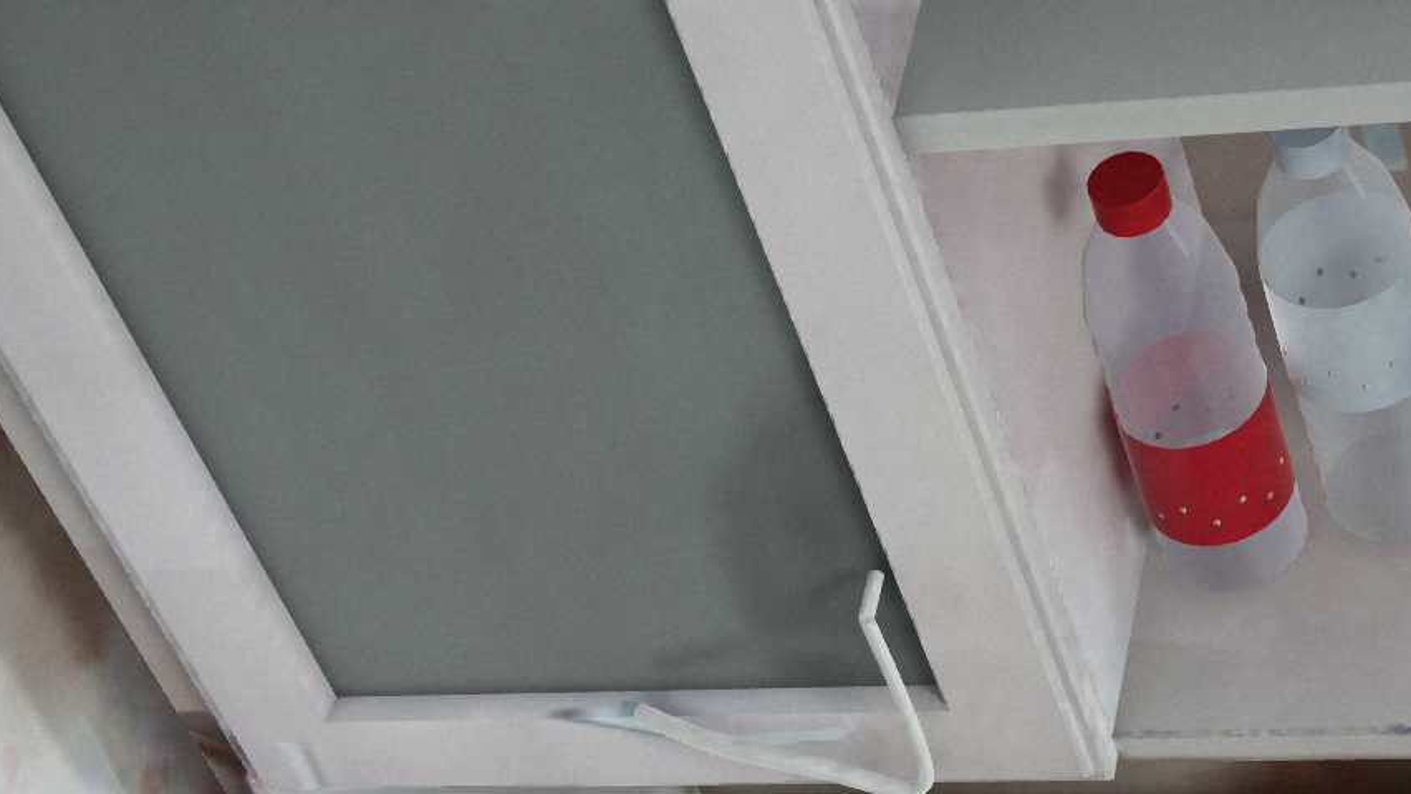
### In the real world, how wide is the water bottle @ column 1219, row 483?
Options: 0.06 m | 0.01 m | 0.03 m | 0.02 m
0.06 m

